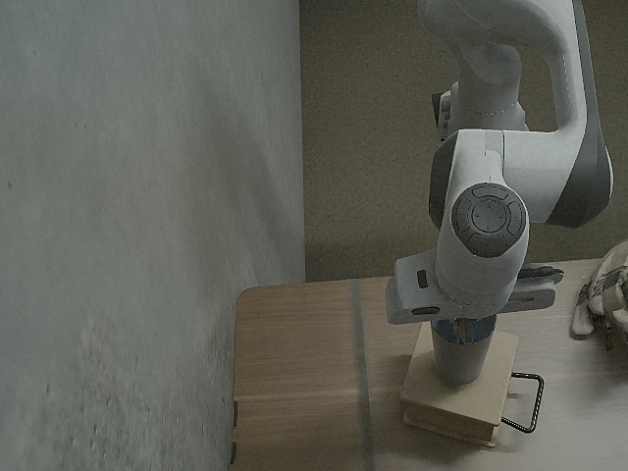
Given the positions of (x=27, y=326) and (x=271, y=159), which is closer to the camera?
(x=27, y=326)

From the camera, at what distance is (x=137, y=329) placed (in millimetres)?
879

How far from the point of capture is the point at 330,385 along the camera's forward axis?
1.264 m

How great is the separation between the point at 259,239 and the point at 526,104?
142.1 centimetres

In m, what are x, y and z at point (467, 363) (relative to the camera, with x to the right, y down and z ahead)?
(0.213, 0.178, 1.031)

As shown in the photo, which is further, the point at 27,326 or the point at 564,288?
the point at 564,288

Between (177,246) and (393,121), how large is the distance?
1.789m

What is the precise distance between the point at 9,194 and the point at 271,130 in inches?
57.43

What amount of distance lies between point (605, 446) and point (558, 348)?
0.566ft

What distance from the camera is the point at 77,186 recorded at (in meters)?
0.754

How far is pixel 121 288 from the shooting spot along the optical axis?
2.760 feet

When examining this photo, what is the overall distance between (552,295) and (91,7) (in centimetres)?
62.9

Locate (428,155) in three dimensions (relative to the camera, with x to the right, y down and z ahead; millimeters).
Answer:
(404, -282, 2622)

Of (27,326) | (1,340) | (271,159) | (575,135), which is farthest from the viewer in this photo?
(271,159)

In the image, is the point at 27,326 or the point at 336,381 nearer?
the point at 27,326

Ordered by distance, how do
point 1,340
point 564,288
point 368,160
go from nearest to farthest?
point 1,340 < point 564,288 < point 368,160

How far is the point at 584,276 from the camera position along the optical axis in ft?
4.321

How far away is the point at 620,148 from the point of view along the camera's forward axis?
8.302ft

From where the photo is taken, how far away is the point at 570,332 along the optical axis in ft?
4.141

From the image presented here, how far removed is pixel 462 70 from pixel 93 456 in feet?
2.992

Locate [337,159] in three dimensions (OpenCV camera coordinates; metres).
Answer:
(0.083, -0.274, 2.667)

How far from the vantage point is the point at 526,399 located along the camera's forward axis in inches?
47.52

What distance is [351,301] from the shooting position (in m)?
1.348
